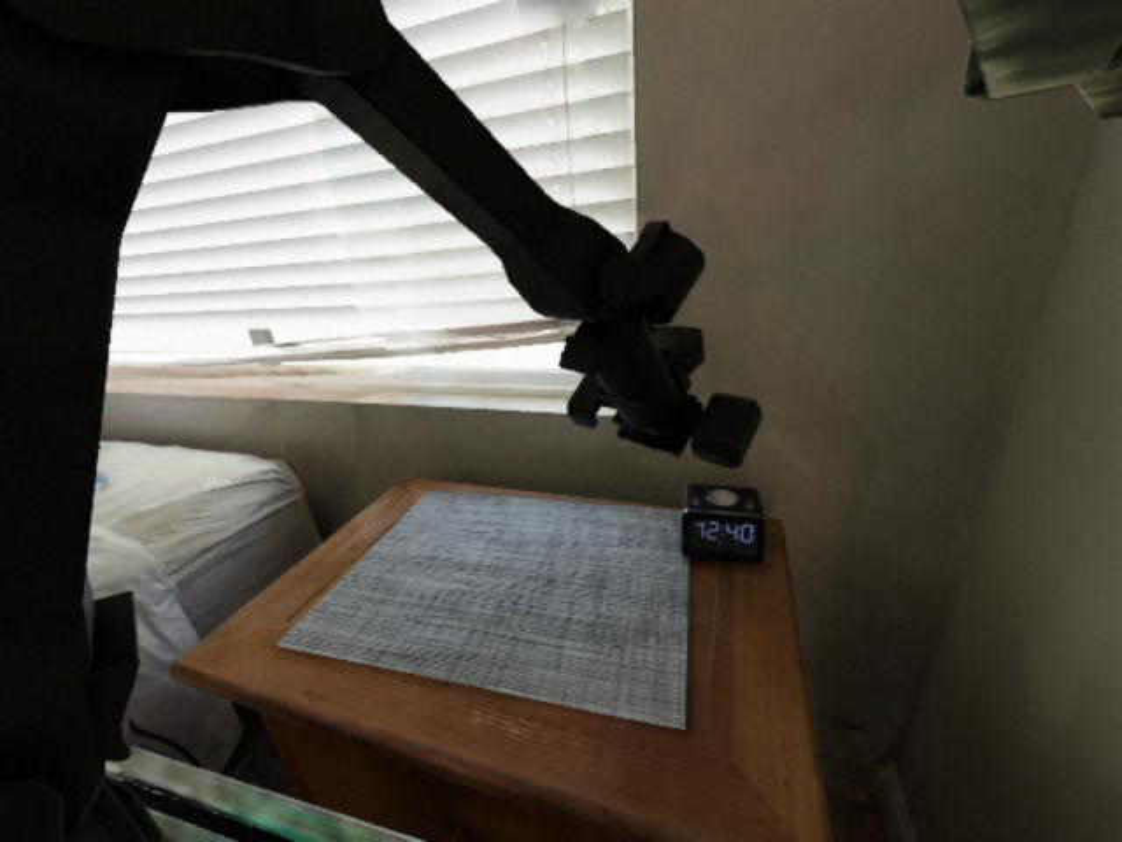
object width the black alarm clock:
0.098m
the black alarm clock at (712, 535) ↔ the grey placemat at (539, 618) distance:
0.235m
